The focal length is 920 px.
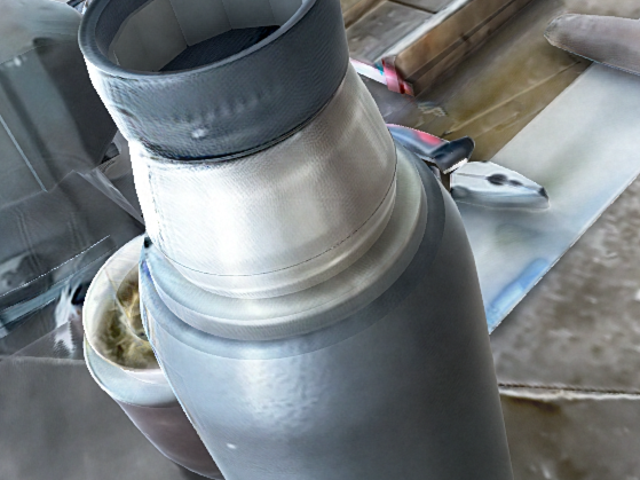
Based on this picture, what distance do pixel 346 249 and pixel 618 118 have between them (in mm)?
428

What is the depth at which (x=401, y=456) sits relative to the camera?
24.7 cm

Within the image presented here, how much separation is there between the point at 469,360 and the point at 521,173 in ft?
1.133

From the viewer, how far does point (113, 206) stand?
57.8 centimetres

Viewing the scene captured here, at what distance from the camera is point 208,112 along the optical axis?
0.600 ft

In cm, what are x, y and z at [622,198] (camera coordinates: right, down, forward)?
(17.8, -2.4, 54.5)

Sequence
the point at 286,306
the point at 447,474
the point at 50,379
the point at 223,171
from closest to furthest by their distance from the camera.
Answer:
the point at 223,171 → the point at 286,306 → the point at 447,474 → the point at 50,379

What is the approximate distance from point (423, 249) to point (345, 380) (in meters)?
0.038

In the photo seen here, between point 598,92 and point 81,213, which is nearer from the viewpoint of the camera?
point 81,213

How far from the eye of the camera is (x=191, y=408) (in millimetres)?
247

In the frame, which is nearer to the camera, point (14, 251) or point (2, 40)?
point (2, 40)

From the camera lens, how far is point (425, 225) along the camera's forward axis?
0.233m

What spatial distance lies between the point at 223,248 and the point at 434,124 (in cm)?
44.6

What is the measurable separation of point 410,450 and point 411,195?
0.228 ft

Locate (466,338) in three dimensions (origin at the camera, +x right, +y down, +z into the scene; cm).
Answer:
(3.9, 2.6, 24.5)

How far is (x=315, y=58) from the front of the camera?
18.8 cm

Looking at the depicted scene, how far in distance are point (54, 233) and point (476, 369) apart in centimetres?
37.8

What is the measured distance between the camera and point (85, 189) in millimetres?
569

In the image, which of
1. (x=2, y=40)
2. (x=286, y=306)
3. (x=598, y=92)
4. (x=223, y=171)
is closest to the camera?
(x=223, y=171)

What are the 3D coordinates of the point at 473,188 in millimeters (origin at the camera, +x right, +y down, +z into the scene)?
(93, -31, 559)

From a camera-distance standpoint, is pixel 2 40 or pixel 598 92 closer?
pixel 2 40

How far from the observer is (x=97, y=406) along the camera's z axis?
0.527 meters

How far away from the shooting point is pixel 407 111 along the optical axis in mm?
651
